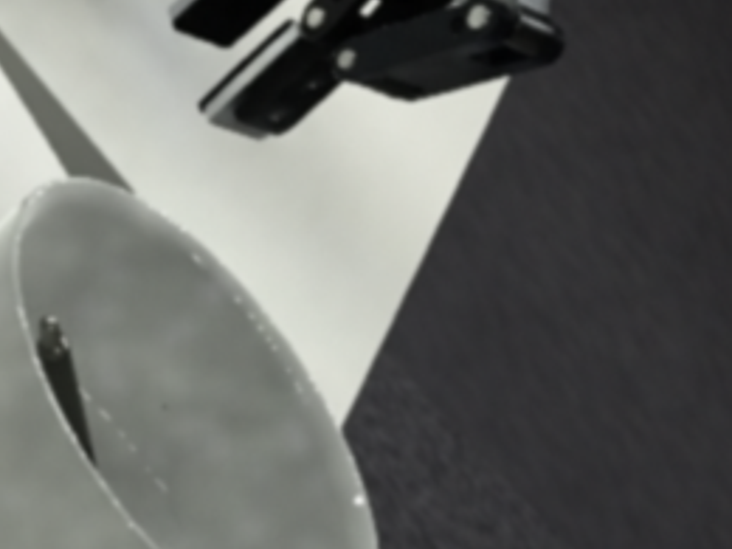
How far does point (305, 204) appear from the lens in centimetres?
151.4

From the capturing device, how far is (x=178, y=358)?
4.003 feet

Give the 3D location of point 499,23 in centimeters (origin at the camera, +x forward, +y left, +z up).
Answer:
(101.0, -3.3, 6.2)

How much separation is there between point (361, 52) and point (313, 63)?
24mm

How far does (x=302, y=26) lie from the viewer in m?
1.058

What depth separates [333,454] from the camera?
1.208 meters

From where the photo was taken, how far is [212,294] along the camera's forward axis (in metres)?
1.213

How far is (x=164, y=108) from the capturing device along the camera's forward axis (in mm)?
1460

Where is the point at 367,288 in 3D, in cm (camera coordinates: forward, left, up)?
(151.6, -0.1, -0.5)

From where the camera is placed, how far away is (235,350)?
1.218 meters

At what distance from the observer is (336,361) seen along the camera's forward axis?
1.457m

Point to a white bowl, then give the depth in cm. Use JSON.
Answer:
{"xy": [4, 496], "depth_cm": 109.3}
